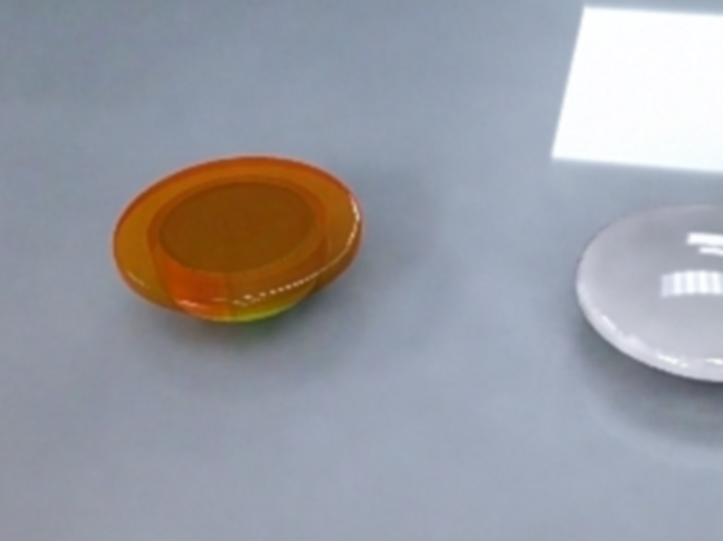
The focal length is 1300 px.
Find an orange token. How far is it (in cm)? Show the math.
Pixel: (223, 236)
Edges: (114, 238), (361, 238)
Apparent size = 361 − 114 = 247 px
Physical size ≈ 3.0 cm
Distance = focal length × physical size ÷ apparent size = 1300 × 3.0 ÷ 247 = 15.8 cm
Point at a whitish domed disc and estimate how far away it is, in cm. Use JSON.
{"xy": [671, 281], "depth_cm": 13.9}
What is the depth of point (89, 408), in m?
0.144
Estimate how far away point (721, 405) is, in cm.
13.8
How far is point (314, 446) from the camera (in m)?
0.137
